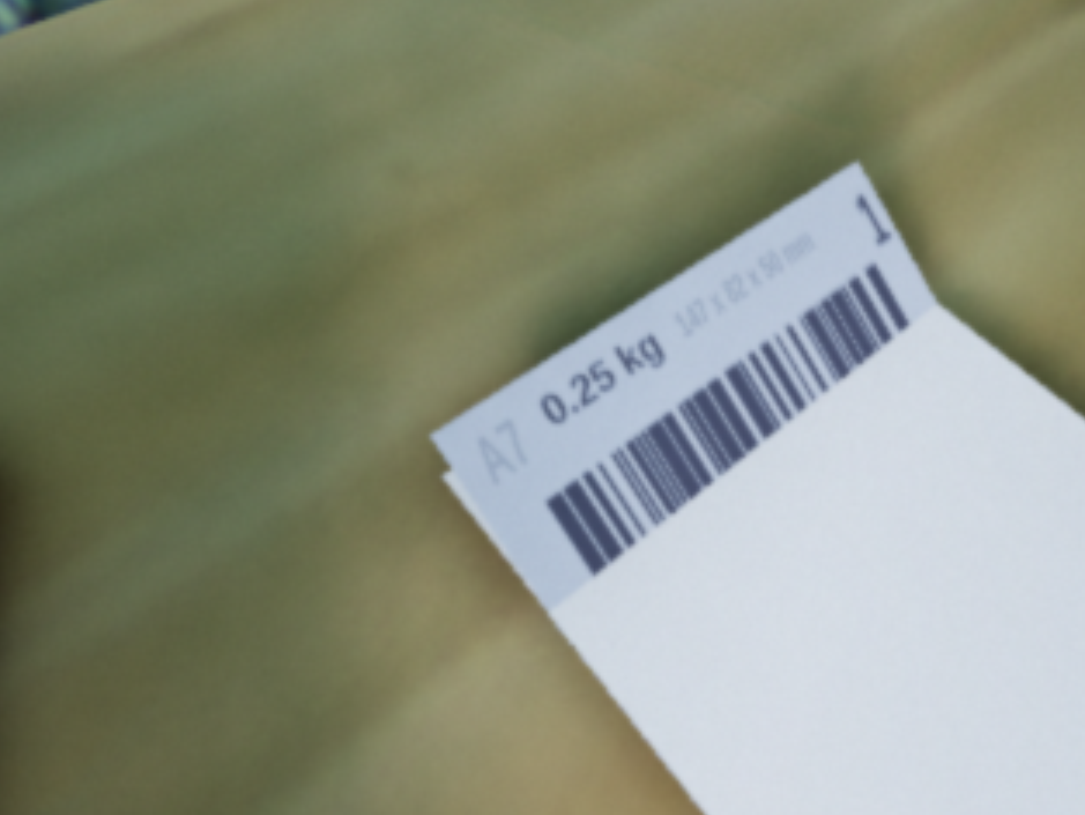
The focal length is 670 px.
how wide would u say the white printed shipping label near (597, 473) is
0.025 m

